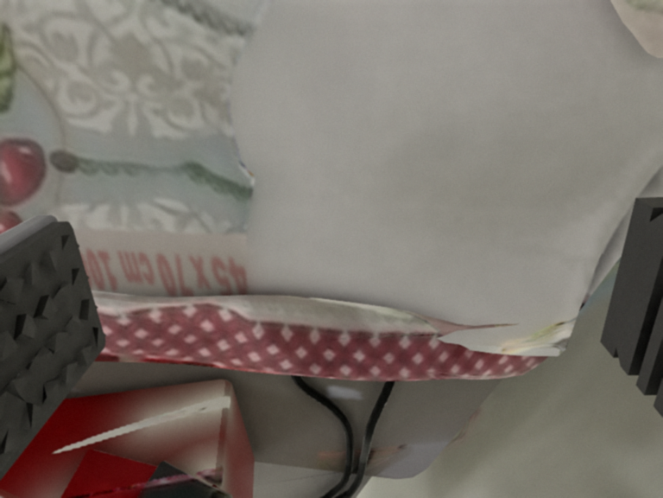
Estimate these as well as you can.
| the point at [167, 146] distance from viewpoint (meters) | 0.167 |
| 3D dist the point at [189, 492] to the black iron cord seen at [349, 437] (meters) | 0.138 |
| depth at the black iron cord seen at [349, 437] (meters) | 0.332 |
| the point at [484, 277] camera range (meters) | 0.216 |
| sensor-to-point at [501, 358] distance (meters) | 0.249 |
